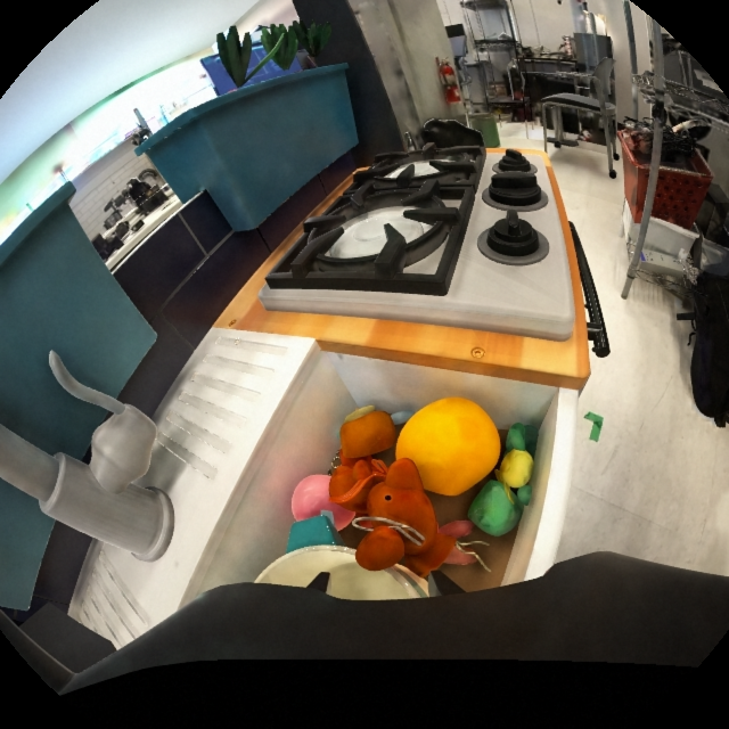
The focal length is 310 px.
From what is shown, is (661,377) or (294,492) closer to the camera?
(294,492)

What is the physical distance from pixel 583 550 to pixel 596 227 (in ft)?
4.206

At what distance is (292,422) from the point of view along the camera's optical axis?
19.1 cm

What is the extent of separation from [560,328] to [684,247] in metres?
1.081

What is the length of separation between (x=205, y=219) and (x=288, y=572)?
275 mm

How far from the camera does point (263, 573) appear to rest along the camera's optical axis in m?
0.151

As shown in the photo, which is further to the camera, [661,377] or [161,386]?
[661,377]

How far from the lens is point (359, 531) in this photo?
208 mm

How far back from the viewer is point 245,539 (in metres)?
0.161

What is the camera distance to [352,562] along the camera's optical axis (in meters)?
0.179

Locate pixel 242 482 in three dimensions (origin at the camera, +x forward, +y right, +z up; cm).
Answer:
(15.5, -6.8, -6.5)

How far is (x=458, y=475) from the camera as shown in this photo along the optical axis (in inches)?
6.21

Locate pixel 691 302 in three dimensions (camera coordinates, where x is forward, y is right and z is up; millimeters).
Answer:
(657, 1188, 225)

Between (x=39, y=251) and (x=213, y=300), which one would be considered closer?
(x=39, y=251)

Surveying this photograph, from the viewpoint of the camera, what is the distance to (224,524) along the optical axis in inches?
5.67

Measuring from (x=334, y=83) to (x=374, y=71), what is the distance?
6.9cm

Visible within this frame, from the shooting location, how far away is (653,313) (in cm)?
70.1

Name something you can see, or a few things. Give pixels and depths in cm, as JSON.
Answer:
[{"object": "orange plush toy", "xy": [395, 519], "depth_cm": 14.1}, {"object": "tap spout", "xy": [40, 482], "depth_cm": 7.8}, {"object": "teal planter", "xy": [238, 147], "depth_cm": 18.7}, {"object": "yellow ball", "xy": [434, 434], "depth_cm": 16.2}, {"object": "grey faucet", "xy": [121, 506], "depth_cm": 11.6}]
